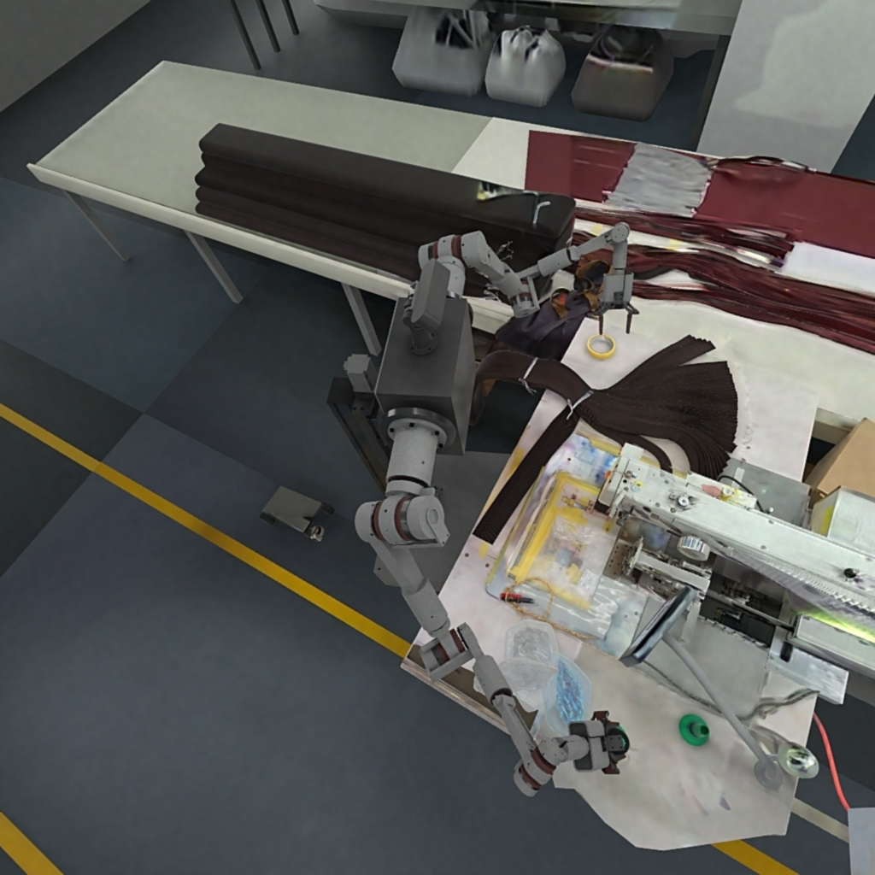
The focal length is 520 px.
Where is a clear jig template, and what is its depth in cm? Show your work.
Location: (569, 549)
Edges: (549, 612), (599, 511)
Size in pixels = sqrt((599 - 549)^2 + (612 - 511)^2) = 113 px
Real size ≈ 33.5 cm
Depth = focal length * real size / size in pixels = 520 * 33.5 / 113 = 154.2 cm
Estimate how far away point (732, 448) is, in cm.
158.6
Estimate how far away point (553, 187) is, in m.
2.396
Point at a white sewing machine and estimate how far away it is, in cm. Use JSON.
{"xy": [836, 561], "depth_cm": 118.2}
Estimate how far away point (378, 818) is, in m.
1.961
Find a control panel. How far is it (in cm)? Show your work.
Location: (656, 624)
Edges: (625, 666), (690, 587)
Size in pixels = sqrt((690 - 625)^2 + (666 - 587)^2) = 102 px
Real size ≈ 23.5 cm
Depth = focal length * real size / size in pixels = 520 * 23.5 / 102 = 119.8 cm
